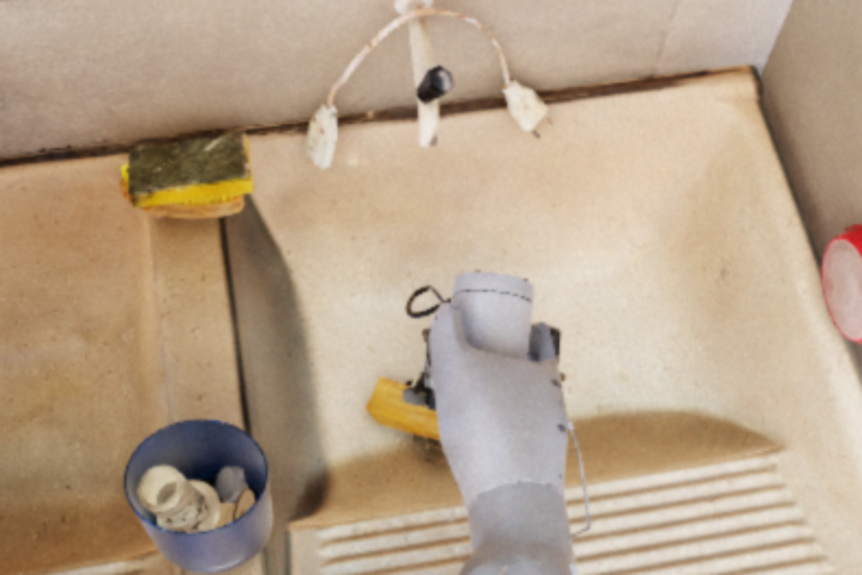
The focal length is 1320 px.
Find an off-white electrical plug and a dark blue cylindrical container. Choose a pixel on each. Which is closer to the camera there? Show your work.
Off-white electrical plug: pixel (321, 153), depth: about 133.5 cm
Dark blue cylindrical container: pixel (223, 549), depth: about 108.7 cm
Compare the depths: 108.7 < 133.5
Closer to the camera: dark blue cylindrical container
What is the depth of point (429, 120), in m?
1.167
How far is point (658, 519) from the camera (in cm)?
128.0
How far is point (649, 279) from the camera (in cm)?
158.4
